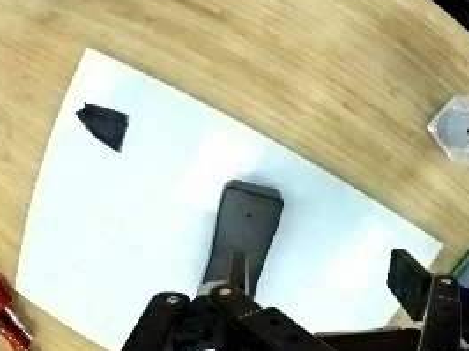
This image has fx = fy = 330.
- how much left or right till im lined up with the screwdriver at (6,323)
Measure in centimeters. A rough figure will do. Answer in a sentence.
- The left/right gap between the gripper fingers and the screwdriver at (6,323) measures 36 centimeters left.
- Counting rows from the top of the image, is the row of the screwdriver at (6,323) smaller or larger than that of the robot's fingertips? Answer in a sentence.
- The row number is larger for the screwdriver at (6,323).
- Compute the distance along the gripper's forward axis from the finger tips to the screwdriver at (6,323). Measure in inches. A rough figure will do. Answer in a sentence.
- Counting only the direction the gripper points, the screwdriver at (6,323) is ahead of the jaw tips by 4 inches.
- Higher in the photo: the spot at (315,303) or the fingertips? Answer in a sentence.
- In the photo, the fingertips appear higher than the spot at (315,303).
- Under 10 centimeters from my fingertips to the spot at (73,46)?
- No.
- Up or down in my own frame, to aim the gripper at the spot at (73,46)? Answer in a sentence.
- In the tool frame, pointing straight at the spot at (73,46) requires the gripper to move up.
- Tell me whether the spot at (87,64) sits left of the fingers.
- Yes.
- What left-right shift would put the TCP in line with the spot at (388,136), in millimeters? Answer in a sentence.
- In the left-right direction, the spot at (388,136) is displaced from the claw by 85 millimeters right.
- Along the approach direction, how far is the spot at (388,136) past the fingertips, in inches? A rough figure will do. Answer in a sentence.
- Along the tool axis, the spot at (388,136) sits beyond the tool tip by 5 inches.
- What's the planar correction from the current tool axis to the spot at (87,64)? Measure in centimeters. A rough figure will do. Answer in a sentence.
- The alignment correction needed for the spot at (87,64) in the end effector's frame is 19 centimeters left and 13 centimeters up.
